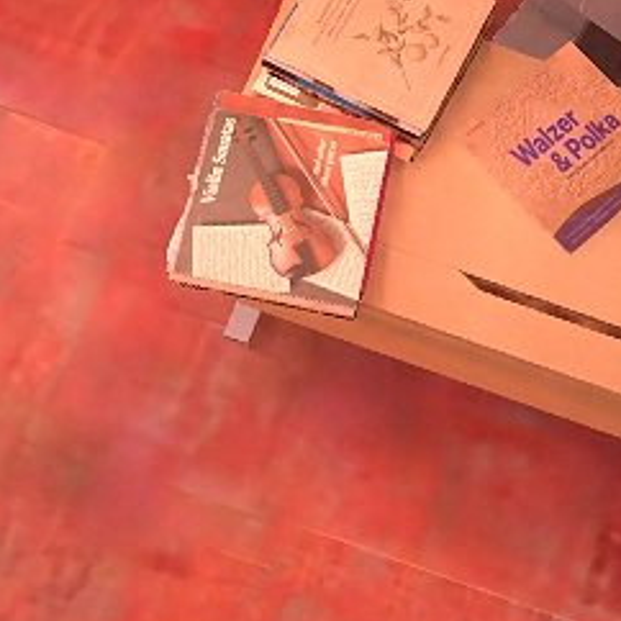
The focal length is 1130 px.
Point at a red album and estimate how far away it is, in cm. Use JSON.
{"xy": [375, 129], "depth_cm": 201.0}
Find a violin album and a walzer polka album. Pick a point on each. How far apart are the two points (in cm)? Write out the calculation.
Violin album: at (291, 198), depth ≈ 193.9 cm
Walzer polka album: at (565, 111), depth ≈ 213.3 cm
Difference in the image plane ≈ 52.4 cm
Depth difference = 213.3 − 193.9 = 19.4 cm
Distance = √(difference in the image plane² + depth difference²) = √(52.4² + 19.4²) = 55.9 cm
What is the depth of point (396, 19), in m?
2.08
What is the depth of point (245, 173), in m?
1.95
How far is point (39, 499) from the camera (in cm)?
248.6
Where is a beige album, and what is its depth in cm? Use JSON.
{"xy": [368, 11], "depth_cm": 208.1}
